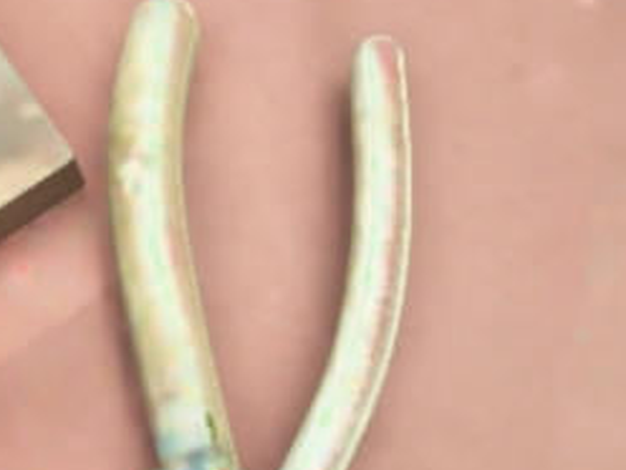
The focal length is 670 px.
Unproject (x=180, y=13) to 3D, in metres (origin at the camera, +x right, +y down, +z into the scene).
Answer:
(-0.028, -0.044, 0.143)

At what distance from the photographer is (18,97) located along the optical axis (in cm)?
13.6

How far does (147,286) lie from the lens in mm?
123

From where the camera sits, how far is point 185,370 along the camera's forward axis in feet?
0.39

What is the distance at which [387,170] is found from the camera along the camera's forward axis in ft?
0.45

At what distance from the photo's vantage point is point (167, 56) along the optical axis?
13.9cm

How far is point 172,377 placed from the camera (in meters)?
0.12

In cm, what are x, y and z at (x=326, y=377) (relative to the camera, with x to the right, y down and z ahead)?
(0.3, 2.8, 12.7)

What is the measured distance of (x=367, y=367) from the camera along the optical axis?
12.4 cm

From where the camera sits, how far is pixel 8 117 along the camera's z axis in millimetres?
134

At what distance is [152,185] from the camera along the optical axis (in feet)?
0.42
